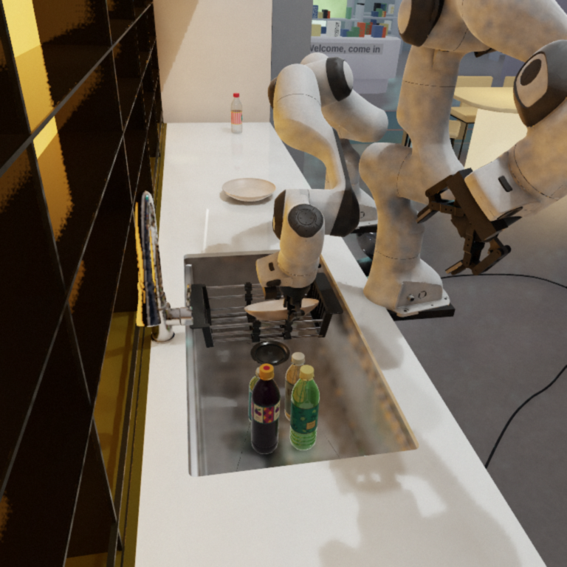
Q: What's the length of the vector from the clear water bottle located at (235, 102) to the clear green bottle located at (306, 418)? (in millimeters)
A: 1876mm
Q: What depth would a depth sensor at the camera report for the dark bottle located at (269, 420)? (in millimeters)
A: 1088mm
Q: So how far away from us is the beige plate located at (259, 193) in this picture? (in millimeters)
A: 1884mm
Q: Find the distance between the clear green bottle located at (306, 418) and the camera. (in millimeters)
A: 1107mm
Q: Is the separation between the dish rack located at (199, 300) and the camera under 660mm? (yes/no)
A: No
